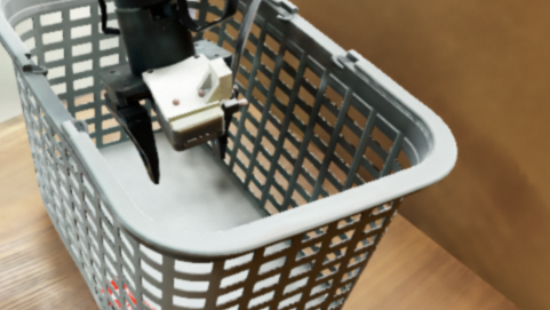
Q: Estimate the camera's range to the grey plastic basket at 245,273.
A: The camera depth at the grey plastic basket at 245,273 is 78.8 cm.
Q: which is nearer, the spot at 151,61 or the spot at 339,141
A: Between the spot at 151,61 and the spot at 339,141, the one closer to the camera is the spot at 151,61.
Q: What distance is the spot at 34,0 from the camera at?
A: The spot at 34,0 is at a depth of 72.4 cm.
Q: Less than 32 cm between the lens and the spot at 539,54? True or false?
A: false
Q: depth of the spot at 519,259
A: From the lens, the spot at 519,259 is about 83.7 cm away.
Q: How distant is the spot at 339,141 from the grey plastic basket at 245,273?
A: The distance of the grey plastic basket at 245,273 from the spot at 339,141 is about 18.9 cm.
